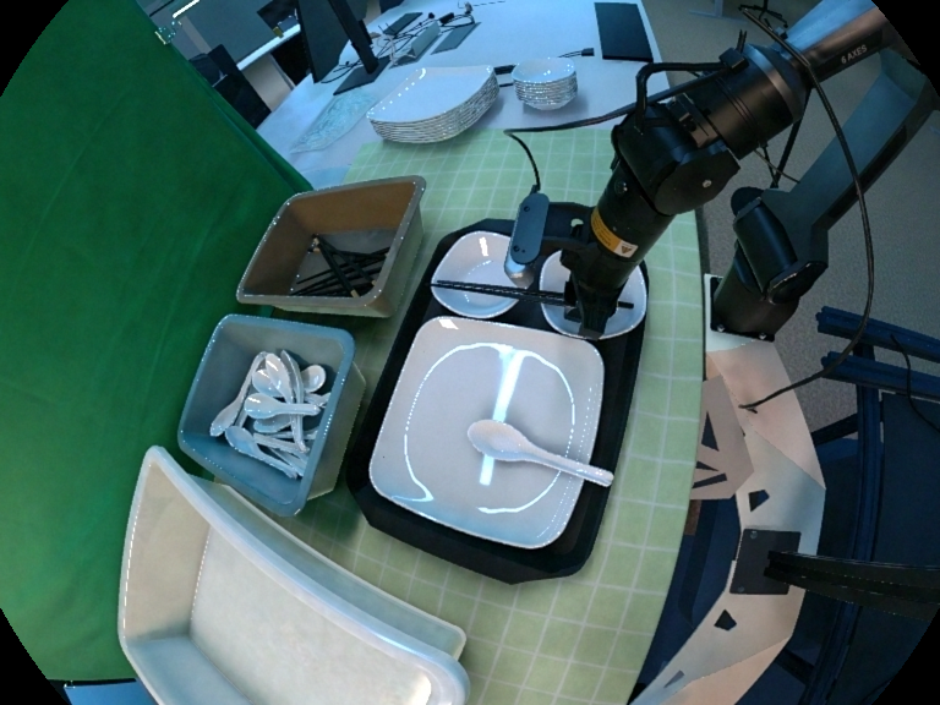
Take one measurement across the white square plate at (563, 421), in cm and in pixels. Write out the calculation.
Actual size ≈ 24.1 cm
Edges: (458, 529), (522, 326)
Size in pixels = √((522 - 458)² + (529 - 326)²) = 213 px
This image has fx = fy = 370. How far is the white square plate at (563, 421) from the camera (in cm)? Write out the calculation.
Depth = focal length × actual size / size in pixels = 370 × 24.1 / 213 = 41.9 cm
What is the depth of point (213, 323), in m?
0.52
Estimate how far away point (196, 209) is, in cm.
44.0
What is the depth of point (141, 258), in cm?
36.9
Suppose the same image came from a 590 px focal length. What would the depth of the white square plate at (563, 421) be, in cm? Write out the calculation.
Depth = focal length × actual size / size in pixels = 590 × 24.1 / 213 = 66.8 cm
